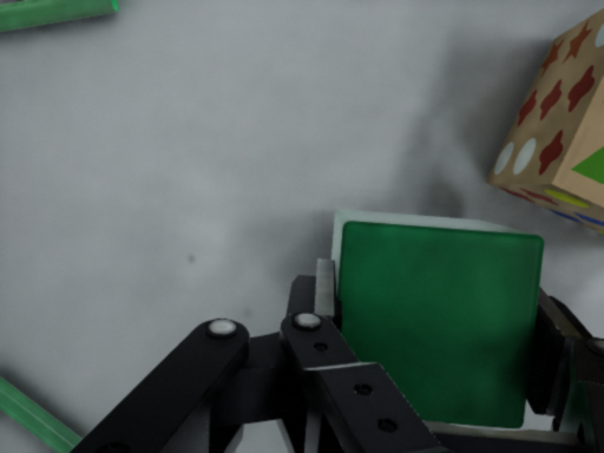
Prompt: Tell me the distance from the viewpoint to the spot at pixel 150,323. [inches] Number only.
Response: 7.7

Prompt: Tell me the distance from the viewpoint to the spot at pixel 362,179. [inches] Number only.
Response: 7.5

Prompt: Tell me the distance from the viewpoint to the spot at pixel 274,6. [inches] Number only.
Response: 7.3

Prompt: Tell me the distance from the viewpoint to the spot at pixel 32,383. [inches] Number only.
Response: 7.9

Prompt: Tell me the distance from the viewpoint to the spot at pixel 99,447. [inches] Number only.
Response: 3.2

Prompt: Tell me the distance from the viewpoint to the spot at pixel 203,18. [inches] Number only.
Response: 7.3

